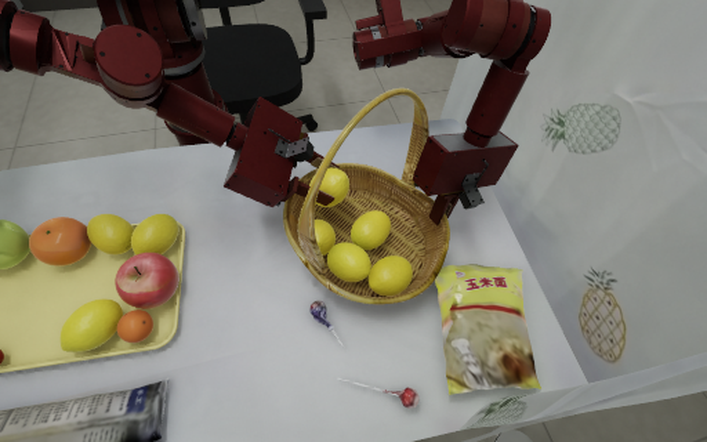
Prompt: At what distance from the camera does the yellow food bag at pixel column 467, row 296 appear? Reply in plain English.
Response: 21.5in from the camera.

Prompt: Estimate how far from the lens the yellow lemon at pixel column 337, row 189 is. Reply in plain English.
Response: Around 21.7in.

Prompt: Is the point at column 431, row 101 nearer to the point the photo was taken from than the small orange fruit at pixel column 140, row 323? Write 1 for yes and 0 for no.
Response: 0

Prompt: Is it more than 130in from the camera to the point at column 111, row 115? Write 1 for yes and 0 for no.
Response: 0

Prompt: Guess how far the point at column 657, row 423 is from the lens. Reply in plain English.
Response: Looks like 46.9in.

